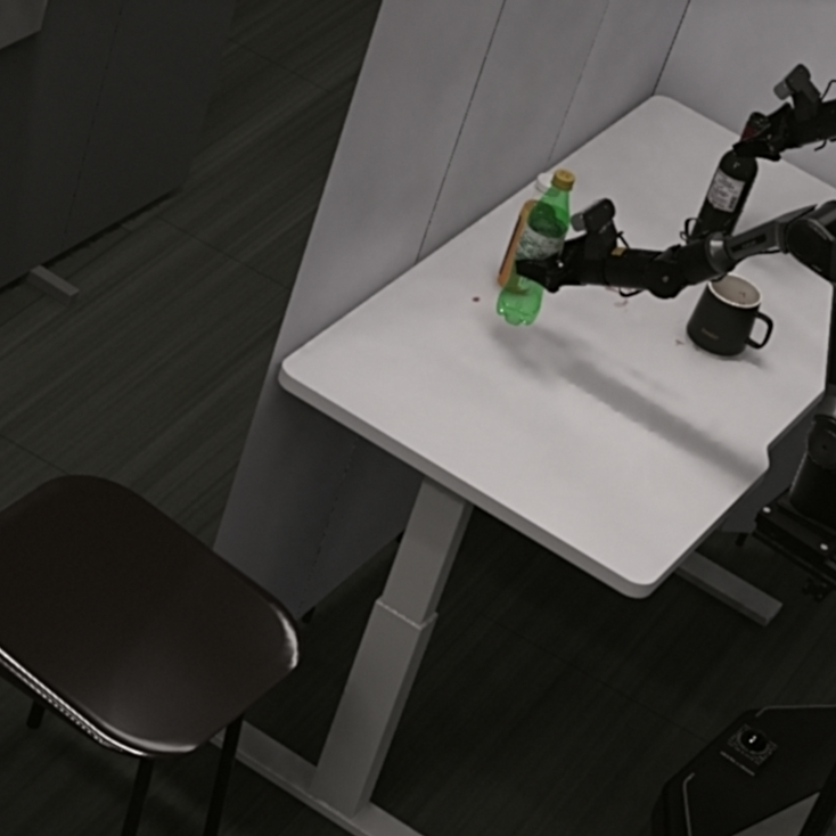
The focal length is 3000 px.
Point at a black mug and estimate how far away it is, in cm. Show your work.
Pixel: (724, 308)
Edge pixels: (716, 355), (752, 282)
Span in the image = √((752 − 716)² + (355 − 282)²) = 81 px
Physical span ≈ 12.2 cm
Depth = focal length × physical span / span in the image = 3000 × 12.2 / 81 = 451.9 cm
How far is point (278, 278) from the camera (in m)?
5.612
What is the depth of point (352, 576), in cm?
498.0
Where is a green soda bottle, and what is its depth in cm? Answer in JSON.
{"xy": [549, 236], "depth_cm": 416.6}
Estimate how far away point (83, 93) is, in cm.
517.1
